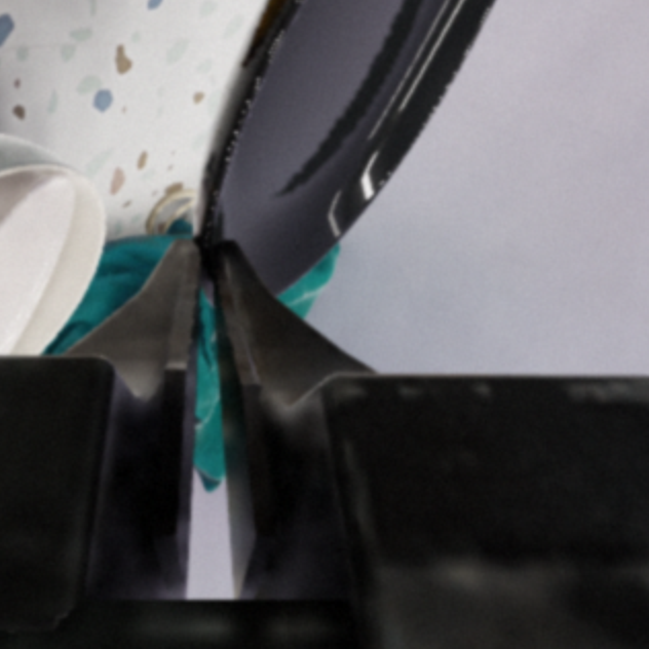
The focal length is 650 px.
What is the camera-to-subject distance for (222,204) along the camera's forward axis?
165mm

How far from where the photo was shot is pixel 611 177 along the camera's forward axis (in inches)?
20.92

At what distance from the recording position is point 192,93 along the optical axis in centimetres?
36.5

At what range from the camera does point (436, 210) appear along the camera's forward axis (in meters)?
0.596

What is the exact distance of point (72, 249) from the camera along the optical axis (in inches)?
10.26

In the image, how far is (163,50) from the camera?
12.36 inches

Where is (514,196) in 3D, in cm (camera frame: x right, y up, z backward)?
(15.1, 10.8, -56.5)

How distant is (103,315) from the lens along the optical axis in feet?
1.106

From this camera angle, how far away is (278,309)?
0.103 meters

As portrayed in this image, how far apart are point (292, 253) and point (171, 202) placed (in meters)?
0.237

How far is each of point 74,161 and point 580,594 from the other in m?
0.326

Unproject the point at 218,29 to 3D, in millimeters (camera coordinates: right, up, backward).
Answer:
(-58, 167, -346)

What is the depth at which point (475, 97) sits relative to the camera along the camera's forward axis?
544 mm

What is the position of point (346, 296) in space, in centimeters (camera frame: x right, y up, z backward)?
(1.8, 3.0, -66.9)

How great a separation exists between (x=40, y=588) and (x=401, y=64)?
0.223 meters
